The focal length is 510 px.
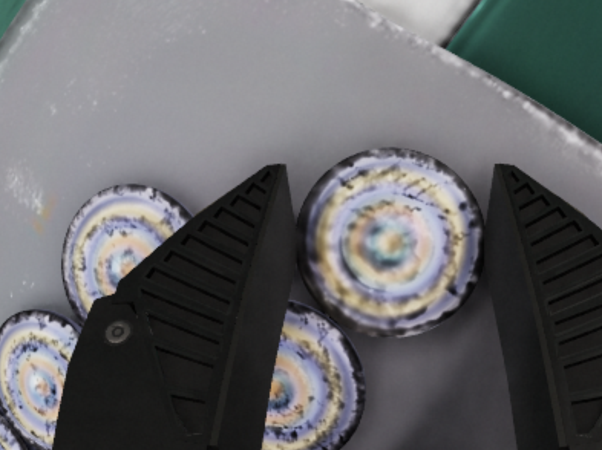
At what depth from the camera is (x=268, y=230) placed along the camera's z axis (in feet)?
0.33

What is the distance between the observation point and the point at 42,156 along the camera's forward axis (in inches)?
5.81

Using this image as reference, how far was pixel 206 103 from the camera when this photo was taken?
13.9 centimetres

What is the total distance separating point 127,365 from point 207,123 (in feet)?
0.26

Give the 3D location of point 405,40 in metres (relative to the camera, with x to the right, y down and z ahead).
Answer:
(0.028, -0.050, 0.129)

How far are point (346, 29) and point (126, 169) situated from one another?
2.93 inches

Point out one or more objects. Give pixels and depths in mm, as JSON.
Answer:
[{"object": "silver disc", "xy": [379, 219], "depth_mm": 122}]

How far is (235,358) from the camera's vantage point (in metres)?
0.08

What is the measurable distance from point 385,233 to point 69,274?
90mm

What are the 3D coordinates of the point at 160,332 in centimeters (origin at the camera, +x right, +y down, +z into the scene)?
(-2.4, 1.9, 8.4)

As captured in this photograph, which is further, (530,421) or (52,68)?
(52,68)

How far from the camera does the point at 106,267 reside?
13.5cm

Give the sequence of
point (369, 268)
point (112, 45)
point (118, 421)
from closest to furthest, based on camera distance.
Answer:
point (118, 421) < point (369, 268) < point (112, 45)

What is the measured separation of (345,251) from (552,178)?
0.190 feet

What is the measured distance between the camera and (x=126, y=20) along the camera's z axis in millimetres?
143

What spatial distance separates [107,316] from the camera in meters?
0.09

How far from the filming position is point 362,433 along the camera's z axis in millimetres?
130
